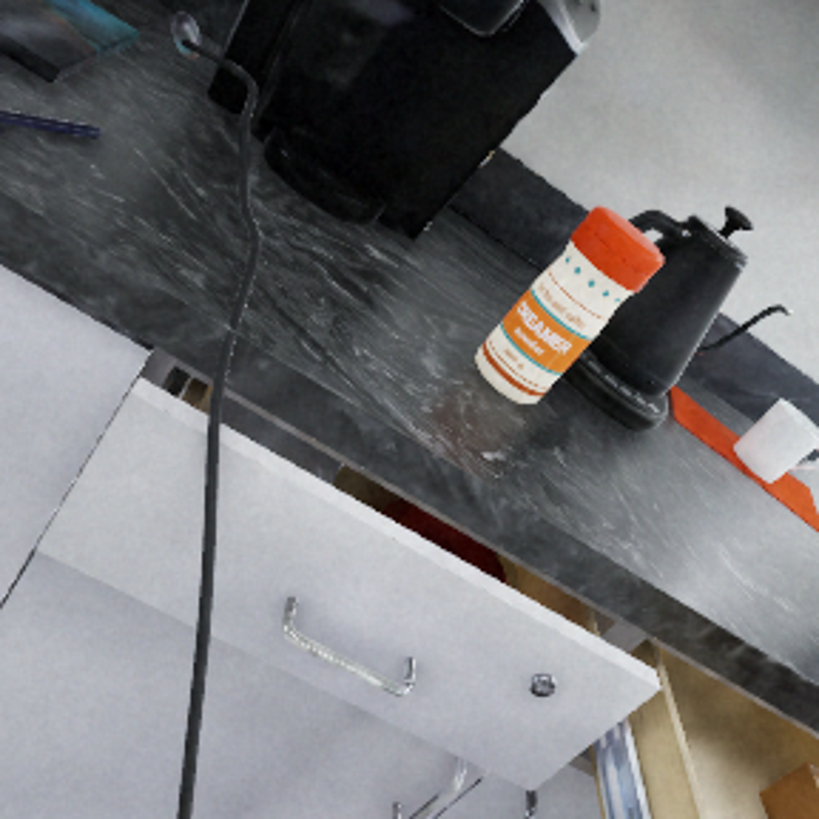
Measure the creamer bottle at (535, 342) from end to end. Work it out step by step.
Actual span ≈ 13.2 cm
Edges: (497, 389), (597, 270)
Span in the image = √((597 - 497)² + (389 - 270)²) = 155 px
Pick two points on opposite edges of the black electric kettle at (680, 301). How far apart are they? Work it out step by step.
Actual span ≈ 15.9 cm
Edges: (619, 378), (720, 253)
Span in the image = √((720 - 619)² + (378 - 253)²) = 161 px
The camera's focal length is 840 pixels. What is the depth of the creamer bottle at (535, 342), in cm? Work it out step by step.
Depth = focal length · actual span / span in the image = 840 · 13.2 / 155 = 71.5 cm
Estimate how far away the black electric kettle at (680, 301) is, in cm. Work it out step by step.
Depth = focal length · actual span / span in the image = 840 · 15.9 / 161 = 83.0 cm
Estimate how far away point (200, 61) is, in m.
0.92
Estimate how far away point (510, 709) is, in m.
0.65
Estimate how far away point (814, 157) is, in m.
1.07
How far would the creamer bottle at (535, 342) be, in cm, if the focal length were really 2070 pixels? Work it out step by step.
Depth = focal length · actual span / span in the image = 2070 · 13.2 / 155 = 176.3 cm
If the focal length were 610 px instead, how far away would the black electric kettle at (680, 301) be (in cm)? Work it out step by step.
Depth = focal length · actual span / span in the image = 610 · 15.9 / 161 = 60.2 cm
